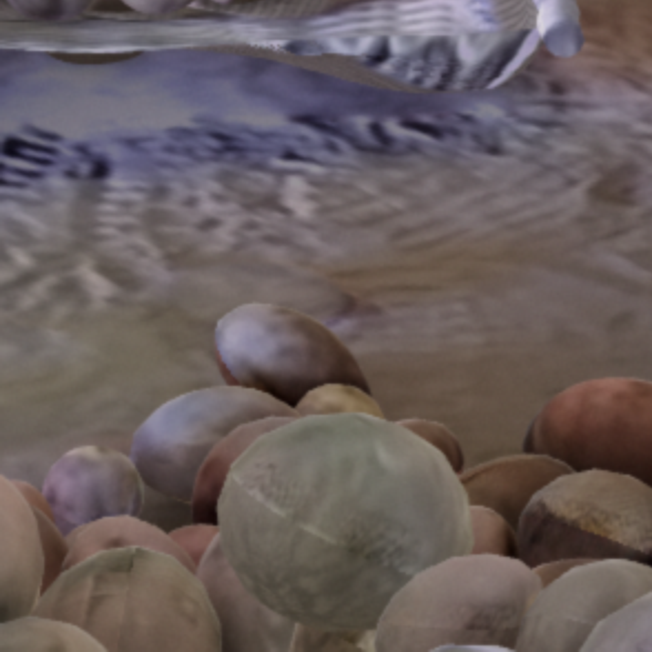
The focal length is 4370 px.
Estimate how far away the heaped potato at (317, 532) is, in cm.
105.5
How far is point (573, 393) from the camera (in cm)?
136.9
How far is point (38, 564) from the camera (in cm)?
118.2
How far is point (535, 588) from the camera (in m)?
0.955
